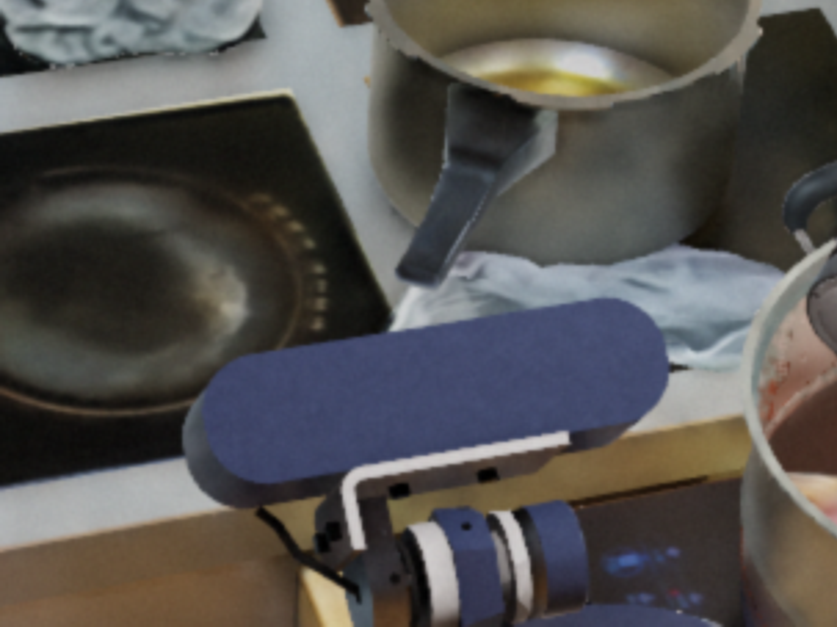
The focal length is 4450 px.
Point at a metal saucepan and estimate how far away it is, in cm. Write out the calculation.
Pixel: (570, 51)
Edges: (370, 78), (745, 70)
Apparent size = √((745 - 370)² + (78 - 70)²) = 375 px
True size ≈ 21.8 cm
Depth = focal length · true size / apparent size = 4450 · 21.8 / 375 = 258.7 cm
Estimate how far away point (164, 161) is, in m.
2.652
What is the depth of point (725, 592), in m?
2.421
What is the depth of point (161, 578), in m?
2.451
